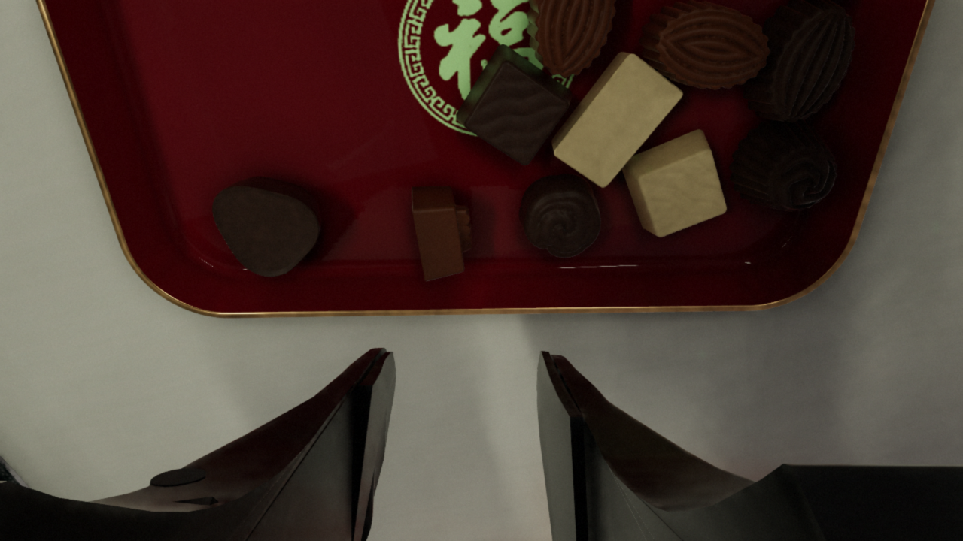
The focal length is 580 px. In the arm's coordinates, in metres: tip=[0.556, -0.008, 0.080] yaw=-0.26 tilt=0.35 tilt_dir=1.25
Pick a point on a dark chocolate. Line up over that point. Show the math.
Dark chocolate: at (507, 82)
Going straight down, the gripper lands at: (469, 241)
Offset right in the image ≈ 0.011 m
Offset up in the image ≈ 0.051 m
Image right, in the arm's axes = (cos(yaw), sin(yaw)) = (cos(-0.26), sin(-0.26)) = (0.966, -0.257)
Image up, in the arm's axes = (-sin(yaw), cos(yaw)) = (0.257, 0.966)
Move = offset right * image right + offset up * image up = 0.011 * (0.966, -0.257) + 0.051 * (0.257, 0.966) = (0.024, 0.046) m
New position = tip + move = (0.556, -0.008) + (0.024, 0.046) = (0.580, 0.038) m
Length of the move = sqrt(0.024^2 + 0.046^2) = 0.052 m
Lined up before the move (within 0.02 m)? 0.052 >= 0.02, so no
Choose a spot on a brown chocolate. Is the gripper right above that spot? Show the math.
Brown chocolate: at (447, 237)
Going straight down, the gripper lands at: (469, 241)
Offset right in the image ≈ -0.007 m
Offset up in the image ≈ 0.004 m
Image right, in the arm's axes = (cos(yaw), sin(yaw)) = (cos(-0.26), sin(-0.26)) = (0.966, -0.257)
Image up, in the arm's axes = (-sin(yaw), cos(yaw)) = (0.257, 0.966)
Move = offset right * image right + offset up * image up = -0.007 * (0.966, -0.257) + 0.004 * (0.257, 0.966) = (-0.006, 0.006) m
New position = tip + move = (0.556, -0.008) + (-0.006, 0.006) = (0.550, -0.002) m
Length of the move = sqrt((-0.006)^2 + 0.006^2) = 0.008 m
Lined up (within 0.02 m)? 0.008 < 0.02, so yes
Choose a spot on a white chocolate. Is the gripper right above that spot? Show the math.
White chocolate: at (627, 114)
Going straight down, the gripper lands at: (469, 241)
Offset right in the image ≈ 0.048 m
Offset up in the image ≈ 0.041 m
Image right, in the arm's axes = (cos(yaw), sin(yaw)) = (cos(-0.26), sin(-0.26)) = (0.966, -0.257)
Image up, in the arm's axes = (-sin(yaw), cos(yaw)) = (0.257, 0.966)
Move = offset right * image right + offset up * image up = 0.048 * (0.966, -0.257) + 0.041 * (0.257, 0.966) = (0.057, 0.027) m
New position = tip + move = (0.556, -0.008) + (0.057, 0.027) = (0.613, 0.019) m
Length of the move = sqrt(0.057^2 + 0.027^2) = 0.063 m
Lined up (within 0.02 m)? 0.063 >= 0.02, so no
